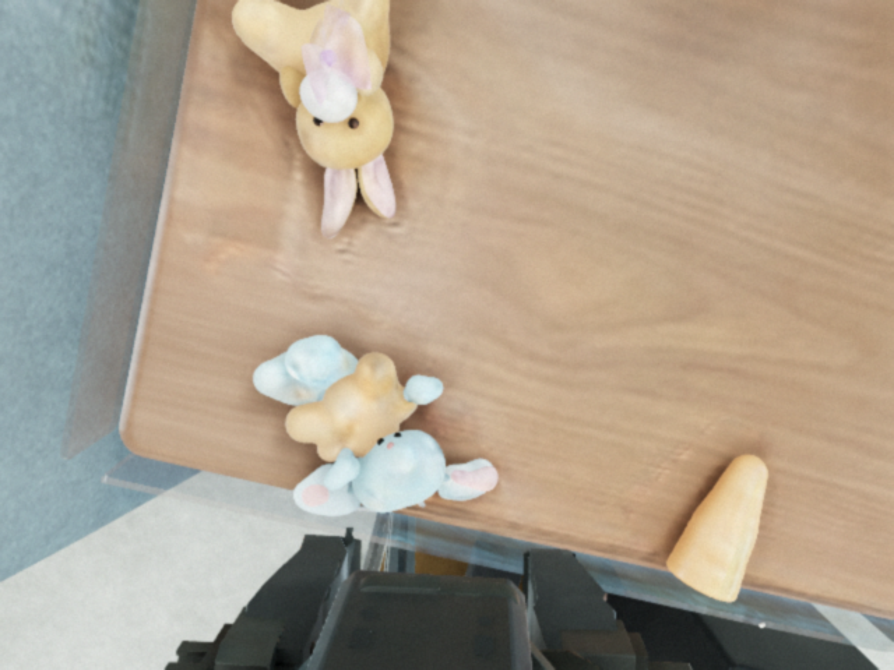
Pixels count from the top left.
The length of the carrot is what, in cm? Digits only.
6.0

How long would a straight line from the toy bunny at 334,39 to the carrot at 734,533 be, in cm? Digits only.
24.4

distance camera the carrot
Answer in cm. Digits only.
27.2

